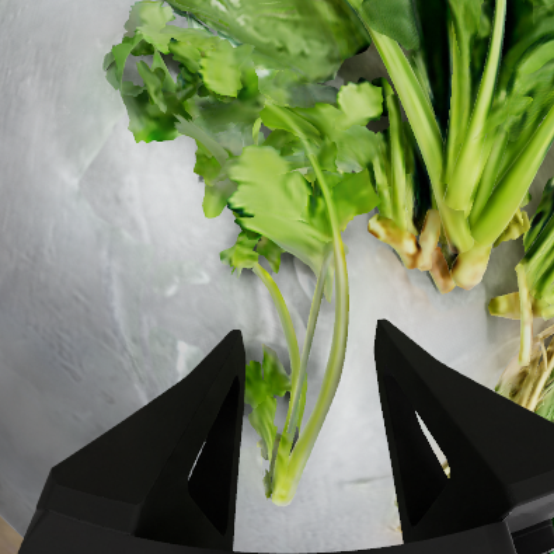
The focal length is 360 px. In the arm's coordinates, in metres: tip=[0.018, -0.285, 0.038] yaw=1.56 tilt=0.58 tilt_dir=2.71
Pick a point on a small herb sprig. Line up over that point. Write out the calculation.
Small herb sprig: at (289, 202)
Where the gripper would land: (288, 324)
Offset right in the image ≈ -0.005 m
Offset up in the image ≈ 0.045 m
Image right, in the arm's axes = (cos(yaw), sin(yaw)) = (cos(1.56), sin(1.56)) = (0.011, 1.000)
Image up, in the arm's axes = (-sin(yaw), cos(yaw)) = (-1.000, 0.011)
Move = offset right × image right + offset up × image up = -0.005 × (0.011, 1.000) + 0.045 × (-1.000, 0.011) = (-0.045, -0.005) m
Target = tip + move = (0.018, -0.285) + (-0.045, -0.005) = (-0.027, -0.290) m
Length of the move = √((-0.045)² + (-0.005)²) = 0.045 m
Lined up to begin with (within 0.02 m)? 0.045 ≥ 0.02, so no
